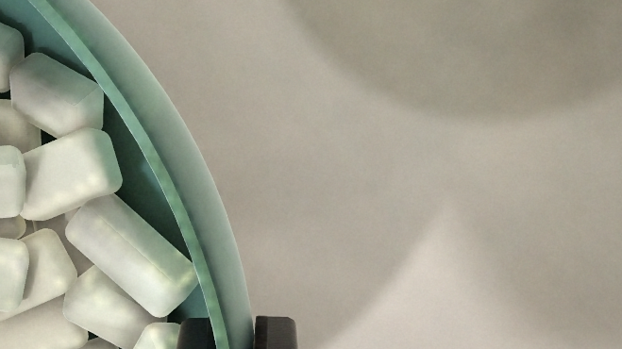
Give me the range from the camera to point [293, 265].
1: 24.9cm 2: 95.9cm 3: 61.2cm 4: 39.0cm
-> 1
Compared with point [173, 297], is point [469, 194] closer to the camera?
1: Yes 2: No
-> 2
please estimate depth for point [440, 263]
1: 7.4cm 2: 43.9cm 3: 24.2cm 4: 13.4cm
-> 3
